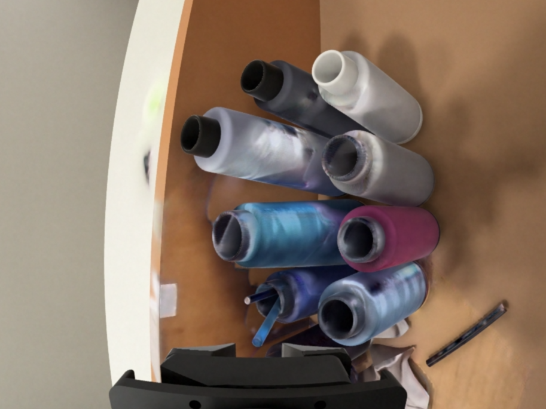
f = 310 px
> Estimate the distance from the camera to the light grey thread cone @ (368, 173). I need it in centimeters. Reply in plain English.
18.7 cm.
> whats closer to the camera the pink thread cone @ (371, 236) or the surface at (154, 408)
Reply in plain English.
The surface at (154, 408) is the nearer one.
> Which has more distance from the camera: the surface at (356, 309) or the white thread cone @ (379, 107)? Reply in plain English.
The white thread cone @ (379, 107) is the farther one.
> The surface at (342, 131) vs the light blue thread cone @ (375, 312): how much deeper into the scene is the first (centimeters)? Reply in plain English.
Around 9.1 cm, I think.
> How far off is the teal thread cone @ (248, 231) from whoever took this picture (centimeters)? Reply in plain English.
About 19.7 cm.
> which is deeper the surface at (308, 403) or the blue pencil @ (275, 307)
Reply in plain English.
That would be the blue pencil @ (275, 307).
> What's the z-distance of the surface at (393, 207) from the camera (centimeters)? Reply in plain English.
Approximately 21.0 cm.
> How far is the surface at (273, 274) from where the picture was taken (centimeters)? Reply in plain English.
About 26.2 cm from the camera.
